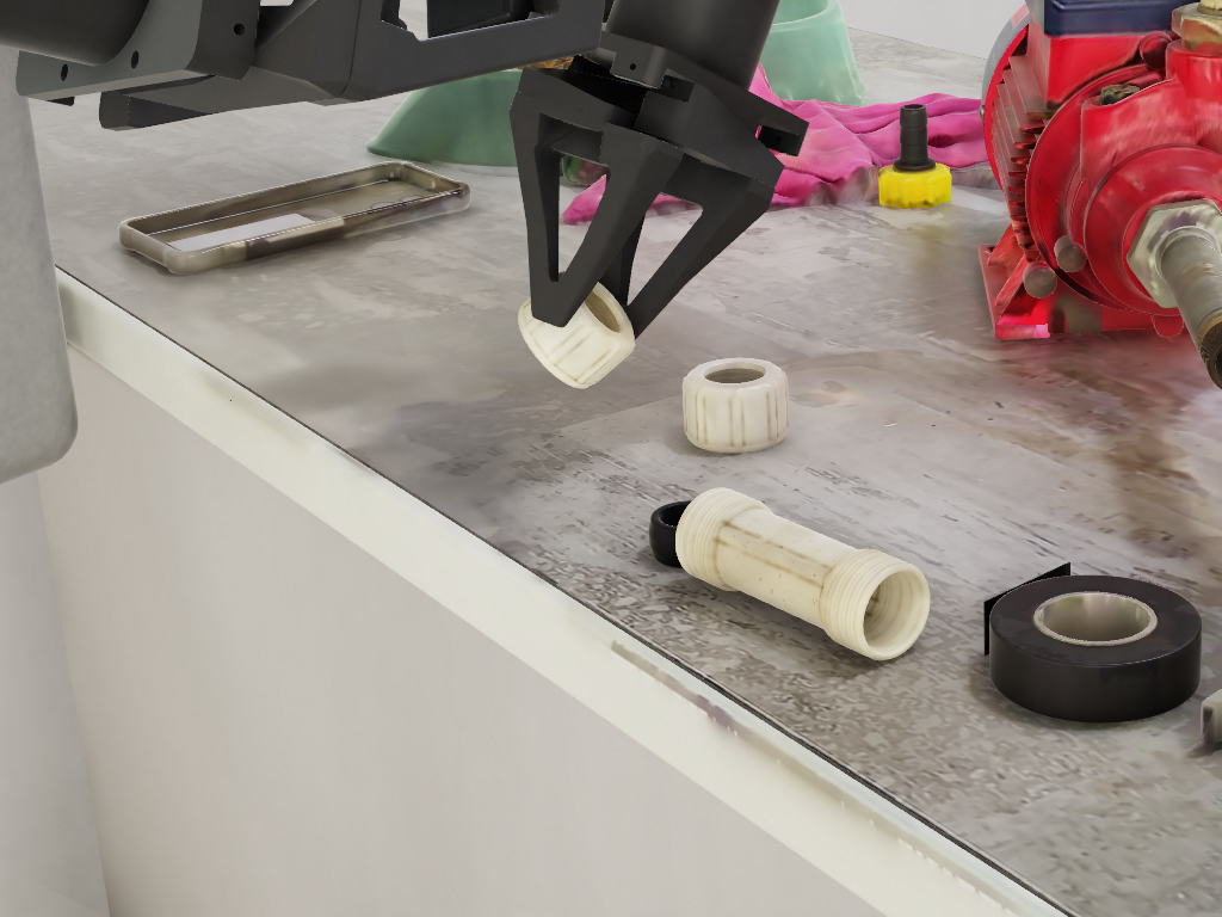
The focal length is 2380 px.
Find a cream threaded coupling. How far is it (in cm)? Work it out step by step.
Pixel: (726, 536)
Endpoints: (785, 611), (819, 533)
Size in the image = √((819 - 785)² + (611 - 533)²) = 85 px
Physical size ≈ 2.6 cm
Distance from the camera = focal length × physical size / size in the image = 2380 × 2.6 / 85 = 72.8 cm
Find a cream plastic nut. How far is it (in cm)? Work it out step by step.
Pixel: (724, 419)
Endpoints: (682, 405), (788, 405)
Size in the image = 788 - 682 = 106 px
Physical size ≈ 4.0 cm
Distance from the camera = focal length × physical size / size in the image = 2380 × 4.0 / 106 = 89.8 cm
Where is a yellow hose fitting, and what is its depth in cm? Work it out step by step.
Pixel: (908, 172)
Endpoints: (914, 104), (914, 207)
Size in the image = 207 - 104 = 103 px
Physical size ≈ 5.1 cm
Distance from the camera = focal length × physical size / size in the image = 2380 × 5.1 / 103 = 117.8 cm
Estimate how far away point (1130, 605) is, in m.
0.703
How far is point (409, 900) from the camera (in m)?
1.695
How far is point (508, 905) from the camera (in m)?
1.544
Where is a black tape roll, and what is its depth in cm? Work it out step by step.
Pixel: (1037, 637)
Endpoints: (984, 642), (1201, 642)
Size in the image = 1201 - 984 = 217 px
Physical size ≈ 6.2 cm
Distance from the camera = focal length × physical size / size in the image = 2380 × 6.2 / 217 = 68.0 cm
